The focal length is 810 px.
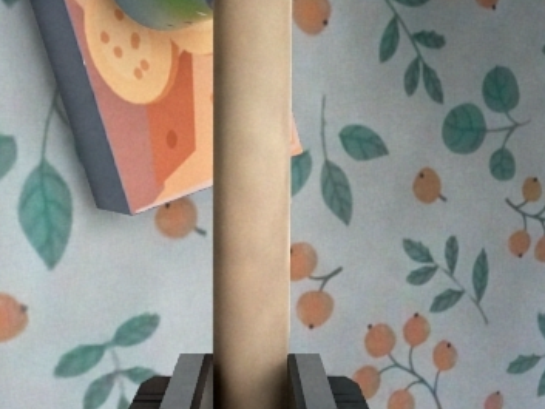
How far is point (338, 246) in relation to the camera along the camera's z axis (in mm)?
464

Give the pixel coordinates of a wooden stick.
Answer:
(241, 196)

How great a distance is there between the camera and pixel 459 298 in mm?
512

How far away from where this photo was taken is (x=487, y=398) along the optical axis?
0.530 m

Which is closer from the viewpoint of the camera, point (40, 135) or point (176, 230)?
point (40, 135)

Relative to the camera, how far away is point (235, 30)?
158mm

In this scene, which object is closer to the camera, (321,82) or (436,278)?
(321,82)

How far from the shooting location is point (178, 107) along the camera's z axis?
35.8 centimetres

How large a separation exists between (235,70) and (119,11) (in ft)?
0.658

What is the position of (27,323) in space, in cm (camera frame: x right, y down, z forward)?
(-11.6, 5.6, 37.8)

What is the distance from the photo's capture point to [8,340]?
0.375 m

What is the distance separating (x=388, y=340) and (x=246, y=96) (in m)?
0.353

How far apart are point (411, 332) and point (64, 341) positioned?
0.214 meters

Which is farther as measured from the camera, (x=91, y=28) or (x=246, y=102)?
(x=91, y=28)

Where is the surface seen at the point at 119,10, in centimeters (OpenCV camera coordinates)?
(-6.4, -8.2, 34.2)

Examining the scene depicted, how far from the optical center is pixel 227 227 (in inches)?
6.25

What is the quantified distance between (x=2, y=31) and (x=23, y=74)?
0.069ft

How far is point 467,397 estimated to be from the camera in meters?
0.521
